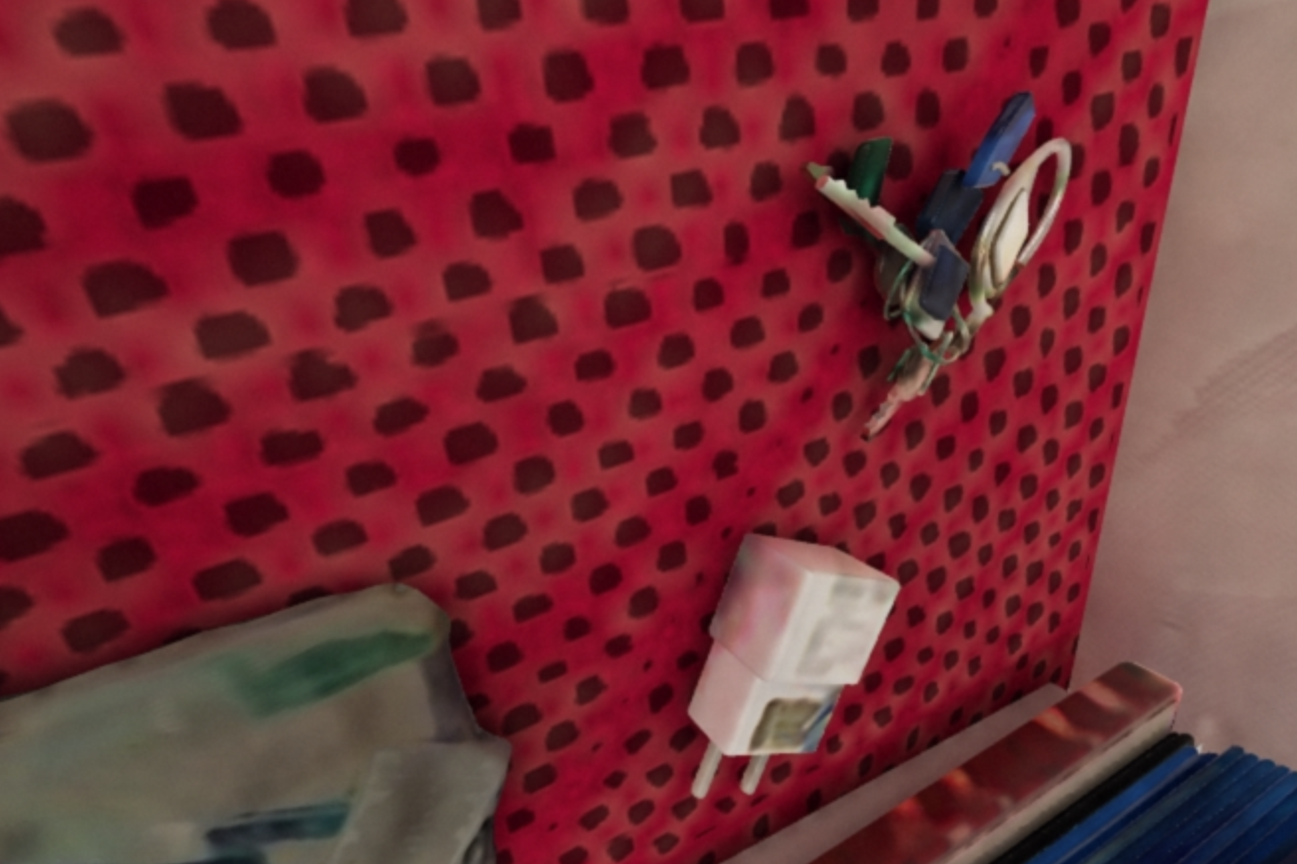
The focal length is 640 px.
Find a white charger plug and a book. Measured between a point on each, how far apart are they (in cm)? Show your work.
White charger plug: at (766, 675), depth: about 14.4 cm
Book: at (859, 861), depth: about 18.1 cm
Gap in the image plane: about 7.5 cm
Depth gap = 18.1 - 14.4 = 3.7 cm
Distance = sqrt(gap in the image plane^2 + depth gap^2) = sqrt(7.5^2 + 3.7^2) = 8.4 cm
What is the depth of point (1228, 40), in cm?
20.1
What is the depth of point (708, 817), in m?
0.191
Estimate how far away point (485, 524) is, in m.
0.130
